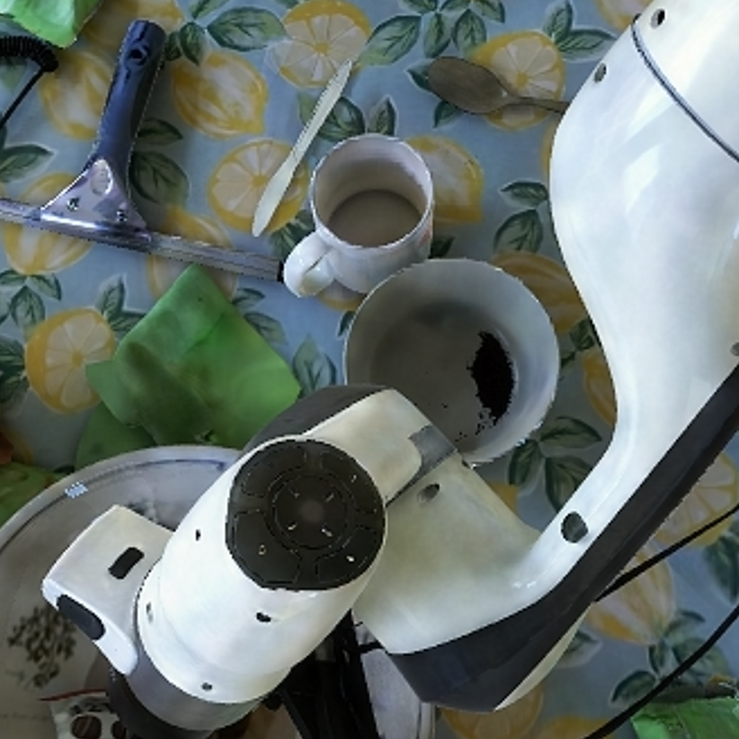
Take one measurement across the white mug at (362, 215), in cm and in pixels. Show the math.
Physical span ≈ 7.9 cm
Edges: (313, 215), (432, 215)
Span in pixels = 432 - 313 = 119 px
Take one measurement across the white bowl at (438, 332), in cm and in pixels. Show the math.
Physical span ≈ 14.5 cm
Edges: (372, 292), (549, 408)
Span in pixels = √((549 - 372)² + (408 - 292)²) = 212 px
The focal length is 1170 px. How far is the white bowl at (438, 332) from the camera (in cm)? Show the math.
Depth = focal length · physical span / span in pixels = 1170 · 14.5 / 212 = 80.0 cm
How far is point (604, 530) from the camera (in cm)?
51.3
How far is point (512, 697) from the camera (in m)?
0.574
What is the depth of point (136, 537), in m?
0.629
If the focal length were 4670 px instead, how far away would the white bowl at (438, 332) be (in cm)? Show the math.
Depth = focal length · physical span / span in pixels = 4670 · 14.5 / 212 = 319.4 cm
